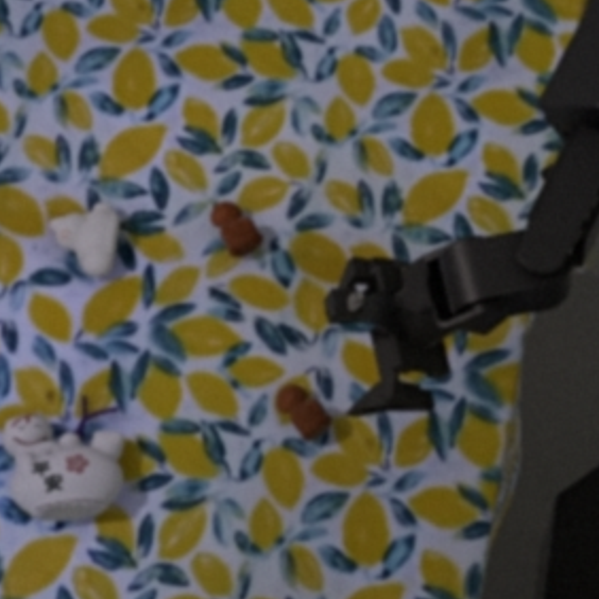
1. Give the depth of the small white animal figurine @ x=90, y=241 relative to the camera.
About 2.29 m.
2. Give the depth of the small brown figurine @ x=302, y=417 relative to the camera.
About 2.21 m.
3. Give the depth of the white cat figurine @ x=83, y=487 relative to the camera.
About 2.16 m.
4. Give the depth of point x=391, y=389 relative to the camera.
About 1.99 m.
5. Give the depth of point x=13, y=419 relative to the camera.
About 2.21 m.
